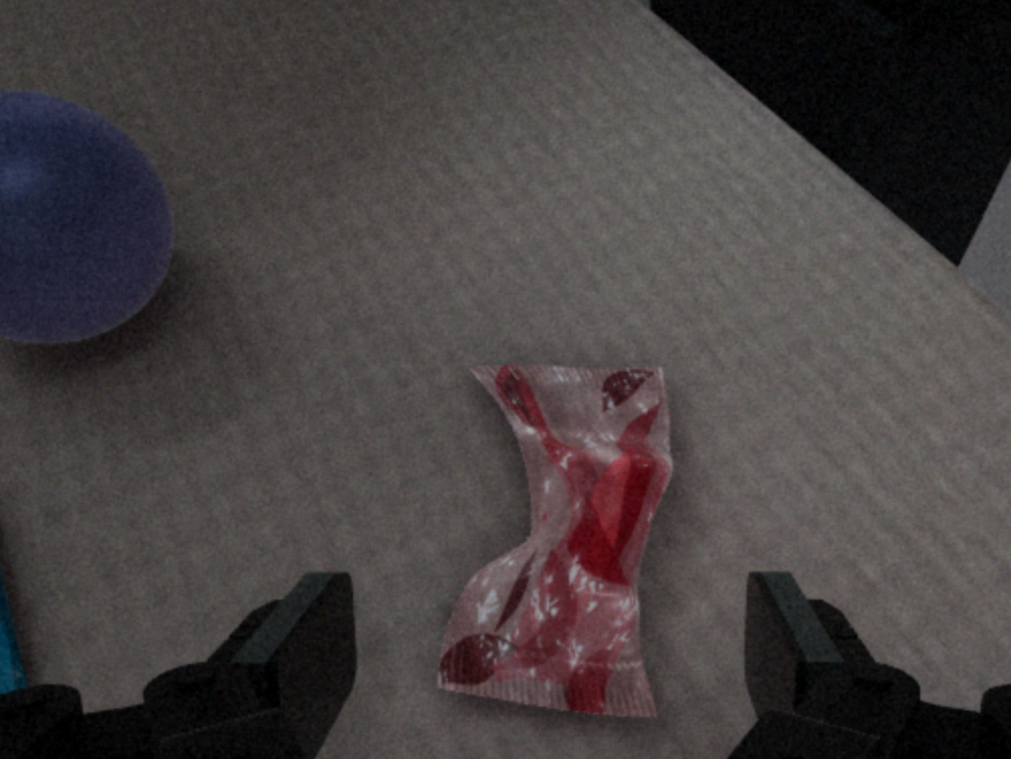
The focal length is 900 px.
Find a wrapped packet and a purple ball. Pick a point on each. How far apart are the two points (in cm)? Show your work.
Wrapped packet: pixel (525, 618), depth: about 19.8 cm
Purple ball: pixel (89, 227), depth: about 21.5 cm
Difference across the image: about 13.9 cm
Depth difference = 21.5 - 19.8 = 1.7 cm
Total distance = sqrt(difference across the image^2 + depth difference^2) = sqrt(13.9^2 + 1.7^2) = 14.0 cm
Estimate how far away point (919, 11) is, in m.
0.326
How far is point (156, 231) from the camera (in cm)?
23.3
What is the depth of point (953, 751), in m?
0.108
